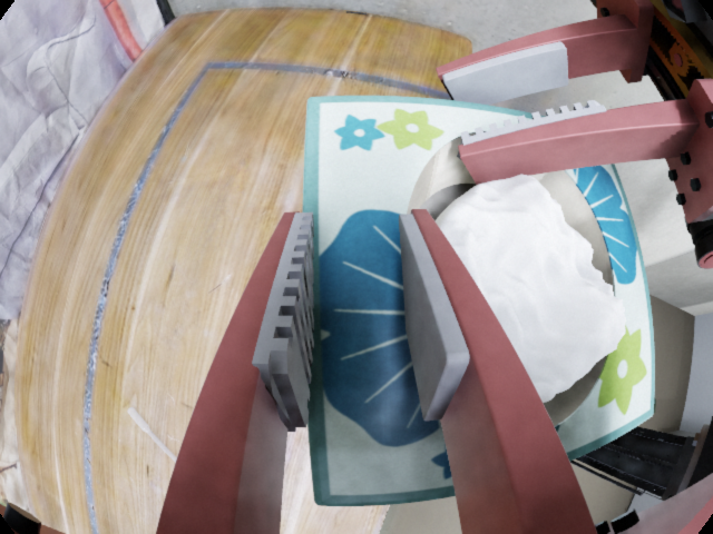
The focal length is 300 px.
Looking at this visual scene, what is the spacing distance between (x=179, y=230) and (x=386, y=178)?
38.2 centimetres

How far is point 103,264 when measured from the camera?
0.345 m

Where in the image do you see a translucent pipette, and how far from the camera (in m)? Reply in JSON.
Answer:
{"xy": [144, 426], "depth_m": 0.290}

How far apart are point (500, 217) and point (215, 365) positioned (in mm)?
69

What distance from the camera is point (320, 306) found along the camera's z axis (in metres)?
0.062

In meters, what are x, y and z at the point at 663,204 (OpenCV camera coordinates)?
(1.055, -0.216, 0.620)

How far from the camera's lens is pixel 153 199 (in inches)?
14.48

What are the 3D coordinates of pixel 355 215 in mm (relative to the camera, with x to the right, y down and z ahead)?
(0, -12, 67)

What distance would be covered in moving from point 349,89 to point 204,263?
338 mm

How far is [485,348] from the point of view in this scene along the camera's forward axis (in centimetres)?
3.4

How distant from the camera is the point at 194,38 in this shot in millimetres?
452

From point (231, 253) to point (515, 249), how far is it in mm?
349

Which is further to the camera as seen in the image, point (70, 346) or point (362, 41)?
point (362, 41)

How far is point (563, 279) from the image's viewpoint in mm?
61

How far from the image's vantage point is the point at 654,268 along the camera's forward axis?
992 millimetres

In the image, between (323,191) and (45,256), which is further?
(45,256)

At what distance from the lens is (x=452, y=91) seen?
0.260 ft
